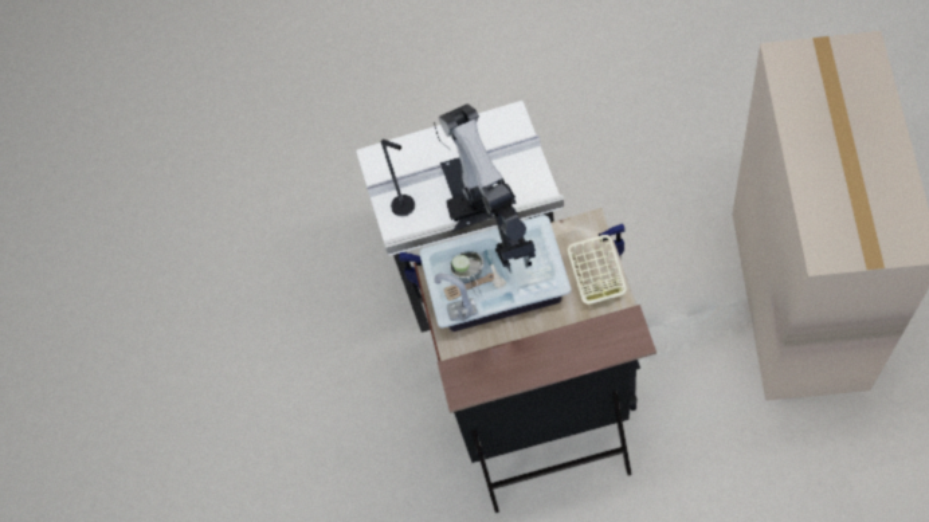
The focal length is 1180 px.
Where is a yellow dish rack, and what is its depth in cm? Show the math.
Position in the image: (608, 293)
Opposite edges: (587, 238), (605, 299)
Span in pixels = √((605 − 587)² + (299 − 238)²) = 64 px
Physical span ≈ 18.6 cm
Depth = focal length × physical span ÷ span in pixels = 1180 × 18.6 ÷ 64 = 342.9 cm
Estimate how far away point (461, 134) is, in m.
3.19
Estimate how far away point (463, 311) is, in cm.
332.0
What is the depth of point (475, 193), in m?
3.44
